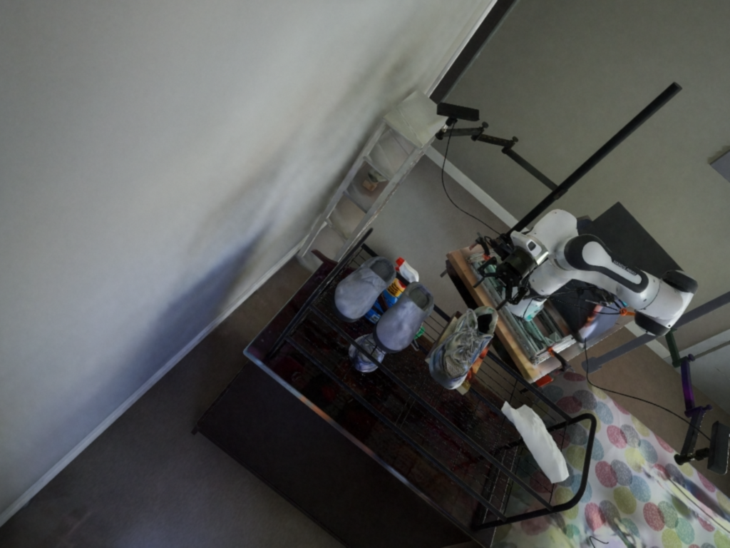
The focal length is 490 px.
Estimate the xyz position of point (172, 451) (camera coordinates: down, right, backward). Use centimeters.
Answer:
(68.4, -74.4, -191.0)

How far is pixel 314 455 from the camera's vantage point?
1.618 m

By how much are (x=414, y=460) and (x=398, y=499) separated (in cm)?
16.3

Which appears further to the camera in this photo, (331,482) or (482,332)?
(331,482)

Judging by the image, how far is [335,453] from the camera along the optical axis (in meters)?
1.544

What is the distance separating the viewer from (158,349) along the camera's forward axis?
172.1 cm

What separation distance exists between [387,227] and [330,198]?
800 millimetres

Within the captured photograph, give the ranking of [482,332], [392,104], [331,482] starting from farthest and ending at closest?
[392,104], [331,482], [482,332]

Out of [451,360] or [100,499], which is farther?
[100,499]

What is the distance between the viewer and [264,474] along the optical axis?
1.896m

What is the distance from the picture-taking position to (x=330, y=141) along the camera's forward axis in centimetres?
164.1

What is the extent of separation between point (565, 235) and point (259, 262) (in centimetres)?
126.1

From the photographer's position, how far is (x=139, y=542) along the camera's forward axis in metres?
1.708

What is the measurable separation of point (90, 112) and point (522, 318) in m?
1.737

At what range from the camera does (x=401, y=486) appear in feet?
4.869

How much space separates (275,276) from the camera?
258.6 centimetres

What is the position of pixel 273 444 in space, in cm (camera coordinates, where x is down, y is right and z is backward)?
(58.9, -31.6, -170.6)
